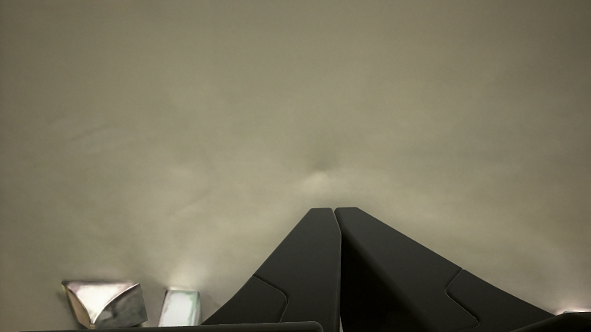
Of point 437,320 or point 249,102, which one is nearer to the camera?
point 437,320

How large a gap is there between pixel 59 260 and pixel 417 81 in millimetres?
87

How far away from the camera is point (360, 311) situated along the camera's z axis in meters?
0.086

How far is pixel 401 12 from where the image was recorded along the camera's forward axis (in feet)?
0.315

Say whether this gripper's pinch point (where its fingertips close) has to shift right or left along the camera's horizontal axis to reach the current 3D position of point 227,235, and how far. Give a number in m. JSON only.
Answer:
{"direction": "left", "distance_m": 0.021}

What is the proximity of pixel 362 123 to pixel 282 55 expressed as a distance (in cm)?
1.9

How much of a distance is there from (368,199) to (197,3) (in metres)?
0.049

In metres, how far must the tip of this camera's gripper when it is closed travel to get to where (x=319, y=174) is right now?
0.012

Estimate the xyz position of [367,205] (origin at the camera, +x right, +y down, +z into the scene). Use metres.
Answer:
(0.014, 0.008, 0.119)

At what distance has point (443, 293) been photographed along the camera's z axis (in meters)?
0.068

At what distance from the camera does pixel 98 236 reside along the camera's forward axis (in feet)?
0.424

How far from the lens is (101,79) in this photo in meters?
0.107

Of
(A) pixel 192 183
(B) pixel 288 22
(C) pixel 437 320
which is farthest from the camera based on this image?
(A) pixel 192 183

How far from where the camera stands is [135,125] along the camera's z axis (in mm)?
112

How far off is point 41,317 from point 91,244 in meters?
0.030

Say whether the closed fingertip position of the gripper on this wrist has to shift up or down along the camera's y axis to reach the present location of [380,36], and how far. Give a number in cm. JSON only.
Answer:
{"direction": "up", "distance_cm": 3.4}

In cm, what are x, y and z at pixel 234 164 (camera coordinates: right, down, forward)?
(-1.2, 0.0, 11.6)

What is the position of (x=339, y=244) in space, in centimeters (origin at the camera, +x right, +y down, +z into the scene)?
(0.6, 1.1, 8.7)

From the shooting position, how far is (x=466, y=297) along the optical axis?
67 millimetres

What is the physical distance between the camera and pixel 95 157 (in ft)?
0.384

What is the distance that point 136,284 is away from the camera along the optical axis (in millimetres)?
136

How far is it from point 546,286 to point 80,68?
103mm

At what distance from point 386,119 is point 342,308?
0.111 feet

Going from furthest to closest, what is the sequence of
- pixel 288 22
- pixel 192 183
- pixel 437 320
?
pixel 192 183
pixel 288 22
pixel 437 320

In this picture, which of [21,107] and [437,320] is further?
[21,107]

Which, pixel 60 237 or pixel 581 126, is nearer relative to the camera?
pixel 581 126

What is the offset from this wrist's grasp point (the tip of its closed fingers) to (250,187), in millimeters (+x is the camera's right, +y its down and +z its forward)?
(-15, -9, 8)
